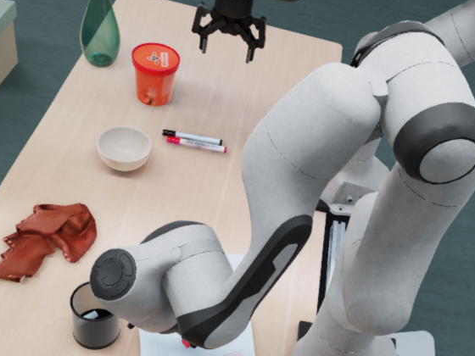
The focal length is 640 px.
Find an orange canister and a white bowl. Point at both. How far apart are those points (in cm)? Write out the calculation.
Orange canister: pixel (161, 92), depth ≈ 160.4 cm
White bowl: pixel (126, 142), depth ≈ 149.3 cm
Difference in the image plane ≈ 15.0 cm
Depth difference = 160.4 - 149.3 = 11.1 cm
Total distance = √(difference in the image plane² + depth difference²) = √(15.0² + 11.1²) = 18.7 cm
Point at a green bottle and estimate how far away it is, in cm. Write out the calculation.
Pixel: (99, 43)
Edges: (81, 27), (118, 27)
Size in the image = 118 - 81 = 37 px
Actual size ≈ 9.0 cm
Depth = focal length × actual size / size in the image = 640 × 9.0 / 37 = 155.7 cm
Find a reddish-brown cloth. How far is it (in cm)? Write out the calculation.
Pixel: (38, 226)
Edges: (1, 253), (94, 219)
Size in the image = √((94 - 1)² + (253 - 219)²) = 99 px
Actual size ≈ 19.0 cm
Depth = focal length × actual size / size in the image = 640 × 19.0 / 99 = 122.8 cm
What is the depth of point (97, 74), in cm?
166.4
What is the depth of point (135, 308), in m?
0.849
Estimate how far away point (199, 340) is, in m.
0.834
